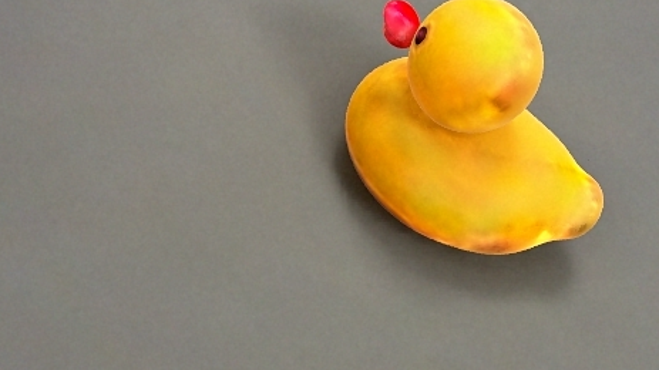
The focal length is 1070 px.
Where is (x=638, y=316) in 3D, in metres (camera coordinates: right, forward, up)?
(0.102, 0.350, -0.043)

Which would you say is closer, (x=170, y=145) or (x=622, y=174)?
(x=170, y=145)

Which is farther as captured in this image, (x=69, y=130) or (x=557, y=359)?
(x=557, y=359)

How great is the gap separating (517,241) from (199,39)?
119mm

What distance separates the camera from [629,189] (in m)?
0.380

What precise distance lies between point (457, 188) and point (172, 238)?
3.29 inches

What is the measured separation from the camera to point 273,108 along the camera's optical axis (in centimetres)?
34.0

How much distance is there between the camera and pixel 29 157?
0.299 metres

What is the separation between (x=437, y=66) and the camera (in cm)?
29.4

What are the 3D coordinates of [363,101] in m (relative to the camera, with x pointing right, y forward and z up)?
(0.010, 0.325, 0.025)

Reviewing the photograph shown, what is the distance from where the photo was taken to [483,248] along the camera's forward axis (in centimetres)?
32.2

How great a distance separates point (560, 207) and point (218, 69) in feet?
0.378

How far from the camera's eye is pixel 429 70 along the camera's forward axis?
29.6cm

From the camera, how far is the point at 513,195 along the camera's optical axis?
31.7cm

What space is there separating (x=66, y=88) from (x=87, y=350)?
0.270ft

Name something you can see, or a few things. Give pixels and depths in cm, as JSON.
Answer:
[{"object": "yellow rubber duck", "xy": [523, 192], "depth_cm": 31.9}]

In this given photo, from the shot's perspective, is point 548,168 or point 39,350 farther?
point 548,168

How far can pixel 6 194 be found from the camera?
0.291 m
